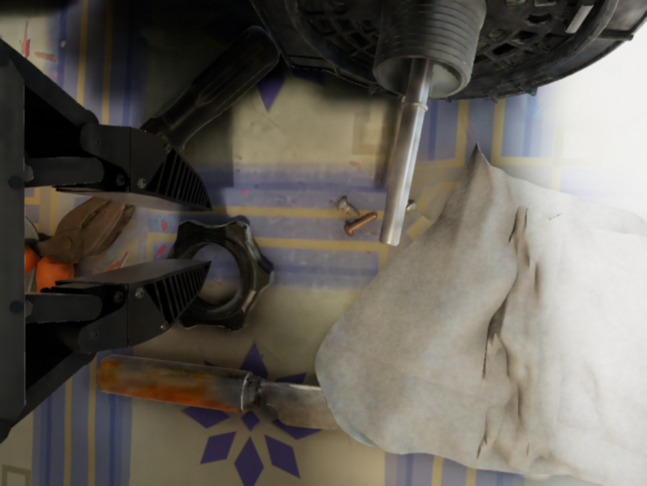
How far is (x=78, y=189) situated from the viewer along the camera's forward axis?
0.116 meters

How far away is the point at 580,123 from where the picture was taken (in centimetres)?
18.5

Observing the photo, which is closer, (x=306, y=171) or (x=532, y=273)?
(x=532, y=273)

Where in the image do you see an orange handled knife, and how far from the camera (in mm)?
(205,386), 202 mm

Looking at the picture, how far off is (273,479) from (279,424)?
3.5 cm

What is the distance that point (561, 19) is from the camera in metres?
0.122

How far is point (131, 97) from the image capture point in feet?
0.738

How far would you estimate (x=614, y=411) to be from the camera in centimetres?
17.8

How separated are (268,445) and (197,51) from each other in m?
0.245

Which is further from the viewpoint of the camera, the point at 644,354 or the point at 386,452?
the point at 386,452

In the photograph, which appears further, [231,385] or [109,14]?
[109,14]

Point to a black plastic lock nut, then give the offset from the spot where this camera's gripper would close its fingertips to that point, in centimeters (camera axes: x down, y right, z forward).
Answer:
(194, 235), offset (0.0, -0.6, 2.7)

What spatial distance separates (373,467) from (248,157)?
0.198 m

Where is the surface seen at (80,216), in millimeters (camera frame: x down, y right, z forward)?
(-17, -151, 221)

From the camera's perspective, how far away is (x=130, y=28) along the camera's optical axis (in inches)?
8.81

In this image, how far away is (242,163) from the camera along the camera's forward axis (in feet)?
0.705

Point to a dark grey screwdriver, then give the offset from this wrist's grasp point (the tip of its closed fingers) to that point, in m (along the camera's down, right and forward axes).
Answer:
(223, 79), offset (-0.085, 0.015, 0.011)

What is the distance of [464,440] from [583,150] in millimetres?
162

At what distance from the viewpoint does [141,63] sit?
0.223 metres

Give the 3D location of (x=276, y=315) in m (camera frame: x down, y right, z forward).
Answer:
(0.044, -0.028, 0.215)
